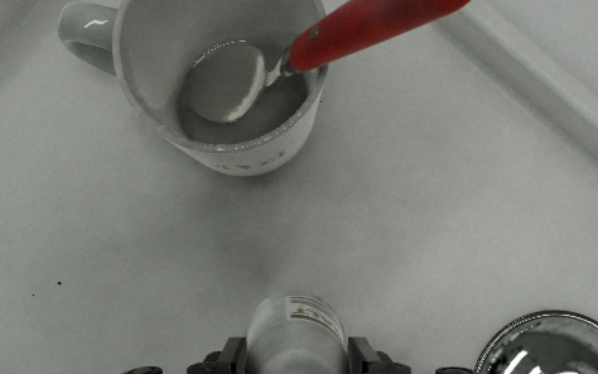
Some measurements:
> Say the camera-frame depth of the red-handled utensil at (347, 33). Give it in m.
0.147 meters from the camera.
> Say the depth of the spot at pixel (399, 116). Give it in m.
0.282 meters from the camera.
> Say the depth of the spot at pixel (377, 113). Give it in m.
0.281 meters from the camera.
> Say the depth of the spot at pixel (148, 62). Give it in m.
0.218 meters from the camera.
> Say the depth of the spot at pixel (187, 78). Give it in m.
0.272 meters from the camera.
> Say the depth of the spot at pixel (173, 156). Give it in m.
0.276 meters from the camera.
